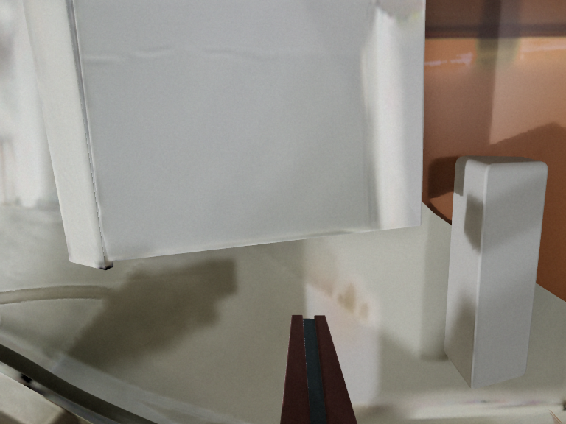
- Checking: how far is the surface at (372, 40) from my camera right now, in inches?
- 8 inches
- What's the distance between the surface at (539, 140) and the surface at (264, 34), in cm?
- 17 centimetres
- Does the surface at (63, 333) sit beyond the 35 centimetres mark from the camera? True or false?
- false
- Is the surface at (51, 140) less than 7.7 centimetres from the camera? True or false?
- false
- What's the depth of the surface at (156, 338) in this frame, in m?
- 0.27 metres
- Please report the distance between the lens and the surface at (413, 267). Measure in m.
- 0.27 metres
